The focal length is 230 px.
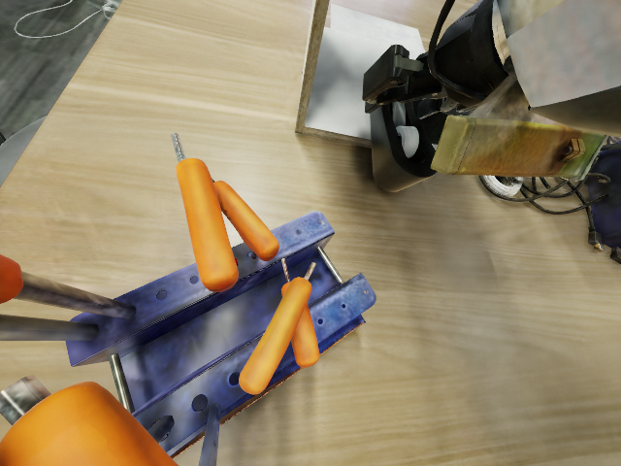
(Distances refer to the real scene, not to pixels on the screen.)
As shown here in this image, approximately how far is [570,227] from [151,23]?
781mm

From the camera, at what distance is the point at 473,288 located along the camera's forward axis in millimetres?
303

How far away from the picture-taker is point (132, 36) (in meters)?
0.38

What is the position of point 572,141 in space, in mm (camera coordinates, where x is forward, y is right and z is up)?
(175, 196, 69)

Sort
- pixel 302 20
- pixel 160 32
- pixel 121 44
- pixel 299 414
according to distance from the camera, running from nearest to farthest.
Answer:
pixel 299 414 < pixel 121 44 < pixel 160 32 < pixel 302 20

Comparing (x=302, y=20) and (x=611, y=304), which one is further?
(x=302, y=20)

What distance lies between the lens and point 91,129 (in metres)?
0.29

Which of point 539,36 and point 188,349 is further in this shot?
point 188,349

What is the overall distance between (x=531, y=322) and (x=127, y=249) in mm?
484

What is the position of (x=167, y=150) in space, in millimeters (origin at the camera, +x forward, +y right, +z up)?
(302, -185, 106)

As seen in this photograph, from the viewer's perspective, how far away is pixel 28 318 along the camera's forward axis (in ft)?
0.33

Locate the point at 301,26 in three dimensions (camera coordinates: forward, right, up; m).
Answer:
(0.486, -0.019, 0.428)

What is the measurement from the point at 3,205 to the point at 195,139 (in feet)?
0.66

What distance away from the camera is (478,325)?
0.928 ft

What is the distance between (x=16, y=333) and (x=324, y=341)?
0.19m

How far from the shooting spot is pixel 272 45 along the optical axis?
440 millimetres

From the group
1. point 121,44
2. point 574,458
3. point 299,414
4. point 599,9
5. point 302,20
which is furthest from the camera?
point 302,20

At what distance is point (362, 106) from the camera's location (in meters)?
0.39

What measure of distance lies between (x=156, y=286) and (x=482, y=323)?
346mm

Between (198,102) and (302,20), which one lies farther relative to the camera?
(302,20)

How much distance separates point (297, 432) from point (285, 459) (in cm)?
2.0

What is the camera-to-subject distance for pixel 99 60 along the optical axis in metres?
0.34

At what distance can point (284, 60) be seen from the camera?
42.8cm
